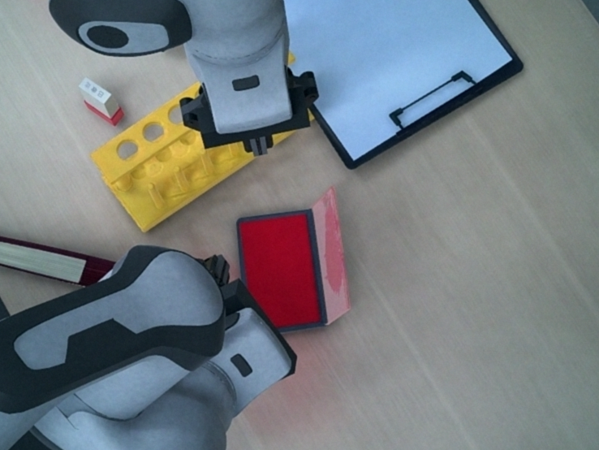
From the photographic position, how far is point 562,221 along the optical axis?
4.947ft

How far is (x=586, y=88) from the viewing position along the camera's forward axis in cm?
154.4

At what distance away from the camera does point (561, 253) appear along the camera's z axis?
1499mm

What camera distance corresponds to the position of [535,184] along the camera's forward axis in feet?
4.985

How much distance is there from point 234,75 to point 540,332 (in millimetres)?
481

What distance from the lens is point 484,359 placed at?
147.5cm

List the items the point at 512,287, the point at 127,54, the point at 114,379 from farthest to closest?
1. the point at 512,287
2. the point at 127,54
3. the point at 114,379

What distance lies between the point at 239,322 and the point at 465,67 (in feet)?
1.633

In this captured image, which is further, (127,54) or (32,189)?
(32,189)

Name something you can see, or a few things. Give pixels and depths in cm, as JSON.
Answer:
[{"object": "yellow test tube rack", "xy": [153, 192], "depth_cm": 146.3}]

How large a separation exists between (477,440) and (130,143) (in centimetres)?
47.8

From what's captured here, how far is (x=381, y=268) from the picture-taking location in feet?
4.938

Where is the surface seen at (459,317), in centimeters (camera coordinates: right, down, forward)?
(16.3, 9.4, 148.8)

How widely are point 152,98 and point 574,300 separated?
0.492m

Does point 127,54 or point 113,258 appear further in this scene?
point 113,258

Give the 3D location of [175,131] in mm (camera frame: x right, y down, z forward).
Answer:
(-124, -94, 1460)

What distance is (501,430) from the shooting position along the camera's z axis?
145.6 cm

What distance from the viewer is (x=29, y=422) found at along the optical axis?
934 mm
